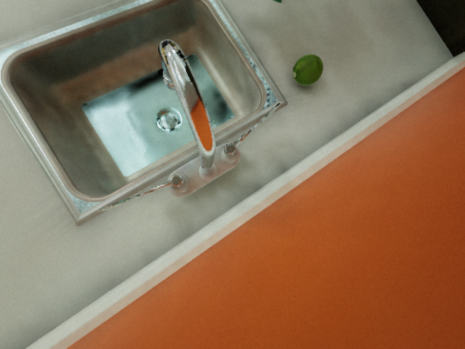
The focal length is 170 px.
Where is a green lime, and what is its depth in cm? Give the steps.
Location: (310, 74)
Edge pixels: (297, 59), (318, 79)
Span in pixels = sqrt((318 - 297)^2 + (79 - 59)^2) = 29 px
True span ≈ 6.0 cm
Depth = focal length * true span / span in pixels = 170 * 6.0 / 29 = 35.2 cm
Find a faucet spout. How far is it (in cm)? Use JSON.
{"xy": [195, 110], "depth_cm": 12.2}
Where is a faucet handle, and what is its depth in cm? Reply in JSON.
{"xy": [231, 150], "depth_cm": 29.6}
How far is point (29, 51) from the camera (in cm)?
32.8
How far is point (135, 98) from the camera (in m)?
0.458
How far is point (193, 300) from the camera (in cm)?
13.4
